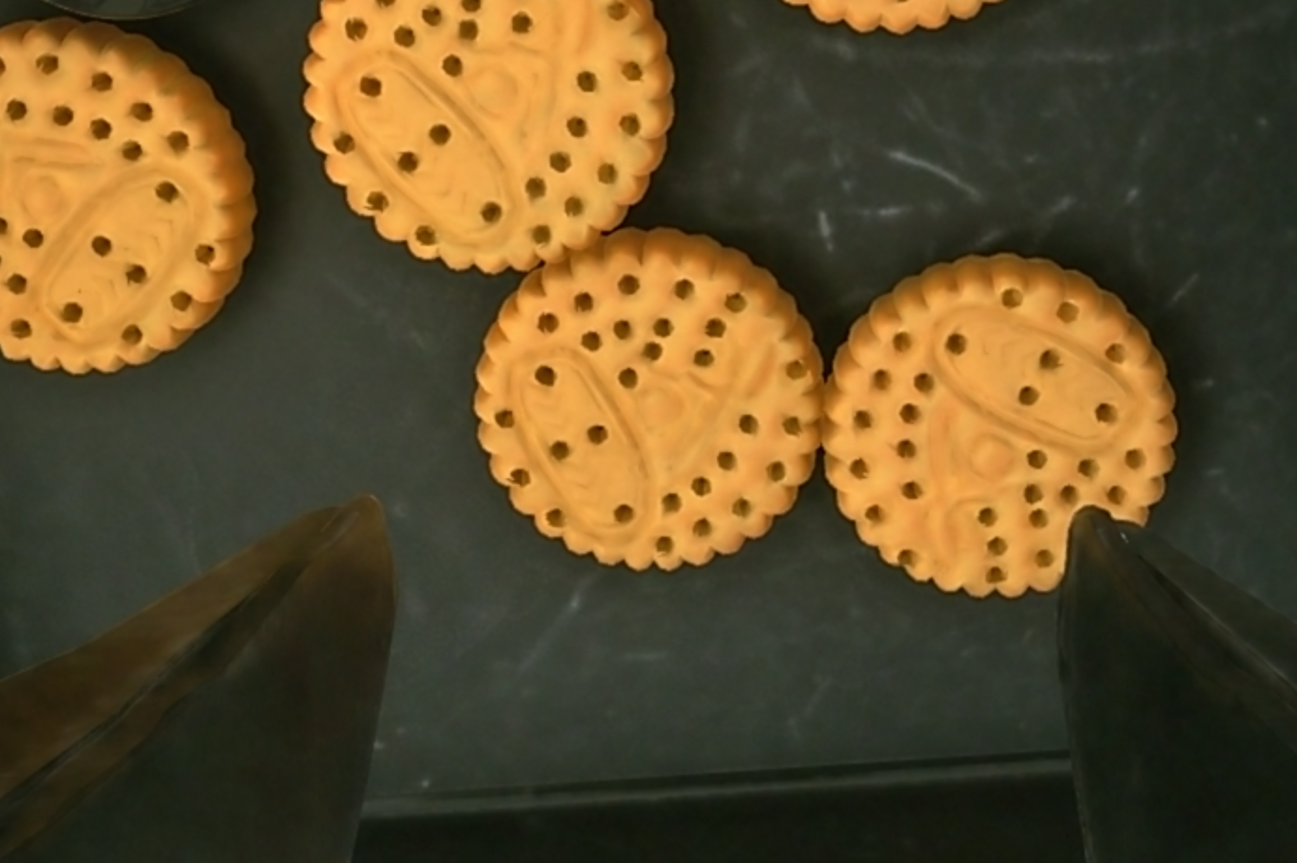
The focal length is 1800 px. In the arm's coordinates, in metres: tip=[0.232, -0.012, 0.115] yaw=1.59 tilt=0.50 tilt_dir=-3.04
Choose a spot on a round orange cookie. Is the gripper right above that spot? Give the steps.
Round orange cookie: at (34, 226)
Going straight down, the gripper lands at: (772, 159)
Error right in the image: about -0.098 m
Error up in the image: about -0.008 m
Image right, in the arm's axes = (cos(yaw), sin(yaw)) = (cos(1.59), sin(1.59)) = (-0.019, 1.000)
Image up, in the arm's axes = (-sin(yaw), cos(yaw)) = (-1.000, -0.019)
Move = error right * image right + error up * image up = -0.098 * (-0.019, 1.000) + (-0.008) * (-1.000, -0.019) = (0.010, -0.098) m
Target = tip + move = (0.232, -0.012) + (0.010, -0.098) = (0.242, -0.110) m
Distance to move = sqrt(0.010^2 + (-0.098)^2) = 0.099 m
Lined up (within 0.02 m)? 0.099 >= 0.02, so no
